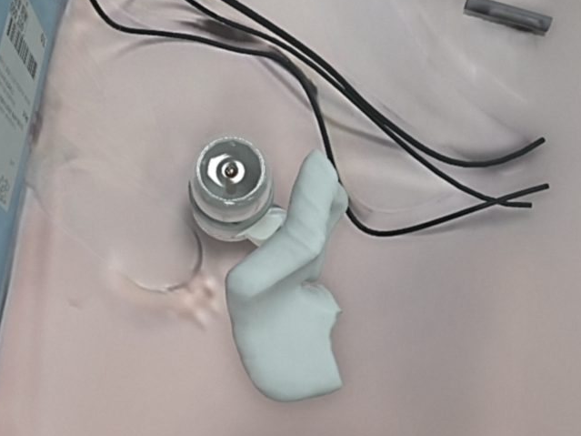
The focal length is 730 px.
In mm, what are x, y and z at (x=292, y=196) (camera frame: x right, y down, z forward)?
(1, -13, 461)

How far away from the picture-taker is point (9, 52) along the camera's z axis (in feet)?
1.470

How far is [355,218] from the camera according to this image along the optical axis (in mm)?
509

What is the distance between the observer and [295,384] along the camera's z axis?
0.455m

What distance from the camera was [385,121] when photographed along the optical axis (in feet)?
1.588

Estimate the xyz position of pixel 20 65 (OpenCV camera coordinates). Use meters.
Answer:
(-0.175, -0.099, 0.469)

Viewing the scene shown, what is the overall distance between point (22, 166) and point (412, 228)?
0.889 ft

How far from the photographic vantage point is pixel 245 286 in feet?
1.403

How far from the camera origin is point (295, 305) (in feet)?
1.529

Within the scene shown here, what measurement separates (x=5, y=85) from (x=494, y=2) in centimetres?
34.5

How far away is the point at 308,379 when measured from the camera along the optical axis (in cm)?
45.6

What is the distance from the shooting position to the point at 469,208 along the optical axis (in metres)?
0.513

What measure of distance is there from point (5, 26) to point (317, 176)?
210 millimetres

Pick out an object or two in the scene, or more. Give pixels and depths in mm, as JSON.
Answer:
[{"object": "pale grey cloth", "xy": [280, 319], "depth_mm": 462}, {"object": "grey rod", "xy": [482, 4], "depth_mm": 549}, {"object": "black cable", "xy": [320, 118], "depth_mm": 526}]
